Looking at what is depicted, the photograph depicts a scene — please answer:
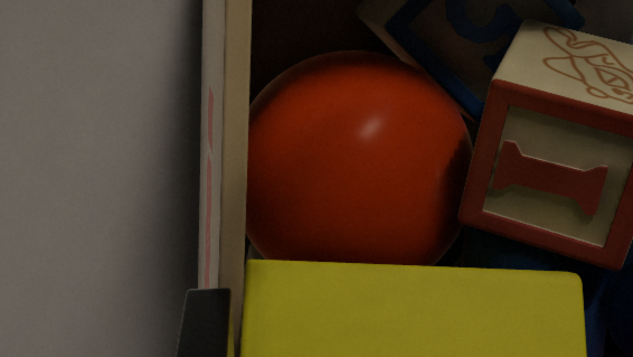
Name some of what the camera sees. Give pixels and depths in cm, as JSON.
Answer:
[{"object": "block", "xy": [547, 141], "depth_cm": 17.2}]

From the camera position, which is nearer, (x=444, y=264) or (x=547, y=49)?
(x=547, y=49)

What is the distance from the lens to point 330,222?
18.5 centimetres

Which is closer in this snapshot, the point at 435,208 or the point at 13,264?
the point at 435,208

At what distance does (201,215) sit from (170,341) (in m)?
0.038

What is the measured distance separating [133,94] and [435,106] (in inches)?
2.85

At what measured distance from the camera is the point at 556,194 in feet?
0.573

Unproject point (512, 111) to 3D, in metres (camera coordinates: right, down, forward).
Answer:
(0.033, -0.011, 0.171)

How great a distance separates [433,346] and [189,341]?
1.98 inches

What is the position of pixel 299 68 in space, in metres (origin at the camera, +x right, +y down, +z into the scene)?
(-0.003, -0.022, 0.198)

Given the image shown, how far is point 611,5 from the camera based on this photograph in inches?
8.32

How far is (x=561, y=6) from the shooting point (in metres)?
0.201

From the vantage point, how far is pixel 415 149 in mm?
186

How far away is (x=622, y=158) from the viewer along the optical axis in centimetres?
16.9

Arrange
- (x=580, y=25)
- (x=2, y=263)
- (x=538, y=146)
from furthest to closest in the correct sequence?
(x=2, y=263), (x=580, y=25), (x=538, y=146)

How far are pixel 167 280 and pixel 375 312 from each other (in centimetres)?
7.7

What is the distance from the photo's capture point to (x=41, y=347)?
0.783 feet

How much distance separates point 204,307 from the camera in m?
0.154
